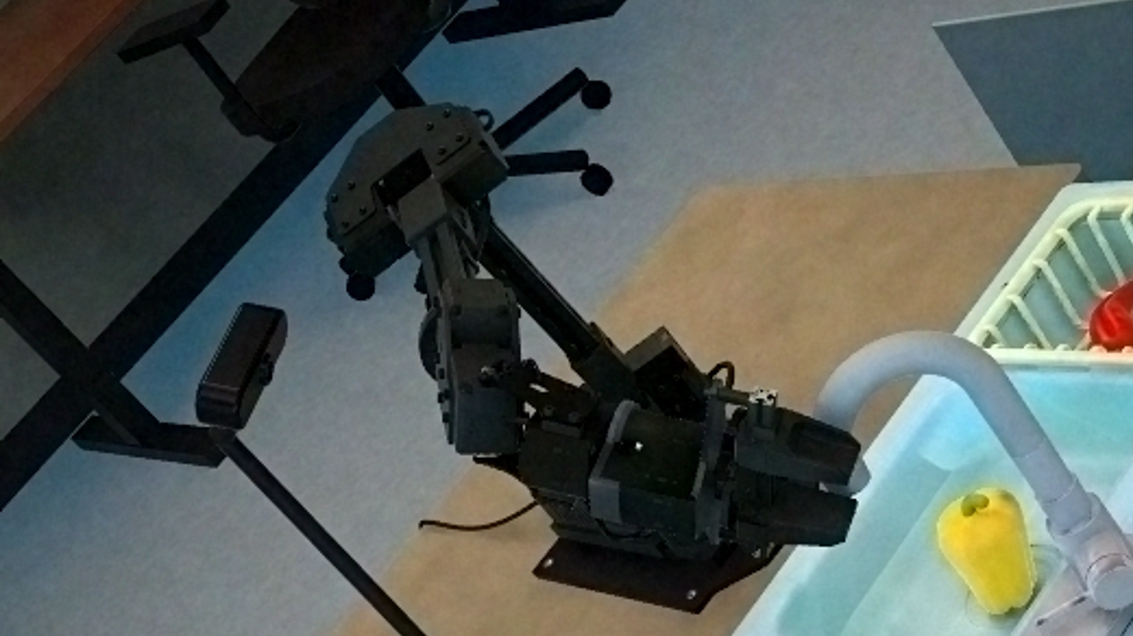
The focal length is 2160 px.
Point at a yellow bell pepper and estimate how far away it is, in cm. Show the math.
Position in the image: (985, 532)
Edges: (954, 568), (1028, 535)
Size in the image = sqrt((1028 - 954)**2 + (568 - 535)**2) = 81 px
Actual size ~ 4.3 cm
Depth = focal length * actual size / size in the image = 2160 * 4.3 / 81 = 114.7 cm
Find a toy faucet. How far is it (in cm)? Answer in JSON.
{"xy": [1129, 560], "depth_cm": 99.0}
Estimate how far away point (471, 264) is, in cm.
112.8
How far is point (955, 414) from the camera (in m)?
1.250
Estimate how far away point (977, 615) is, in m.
1.187
